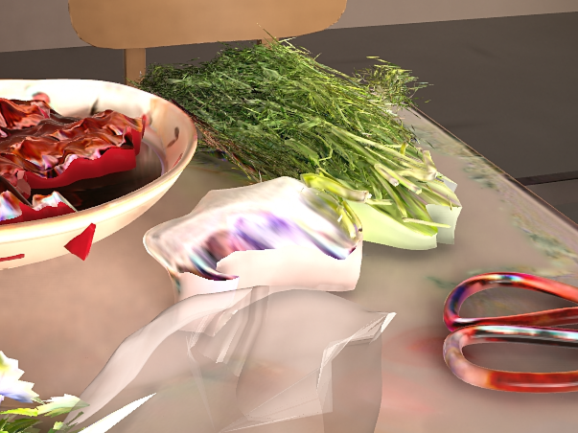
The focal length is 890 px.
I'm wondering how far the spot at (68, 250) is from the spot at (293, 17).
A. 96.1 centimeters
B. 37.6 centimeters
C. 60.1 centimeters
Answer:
A. 96.1 centimeters
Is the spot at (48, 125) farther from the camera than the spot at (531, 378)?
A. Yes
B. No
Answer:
A. Yes
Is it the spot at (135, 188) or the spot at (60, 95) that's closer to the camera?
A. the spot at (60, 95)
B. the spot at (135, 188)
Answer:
B. the spot at (135, 188)
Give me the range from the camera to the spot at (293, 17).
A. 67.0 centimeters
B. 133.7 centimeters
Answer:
B. 133.7 centimeters
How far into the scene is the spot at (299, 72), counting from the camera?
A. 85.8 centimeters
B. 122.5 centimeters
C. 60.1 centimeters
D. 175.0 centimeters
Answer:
C. 60.1 centimeters
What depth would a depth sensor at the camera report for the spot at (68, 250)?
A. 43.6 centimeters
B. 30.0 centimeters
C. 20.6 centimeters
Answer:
A. 43.6 centimeters
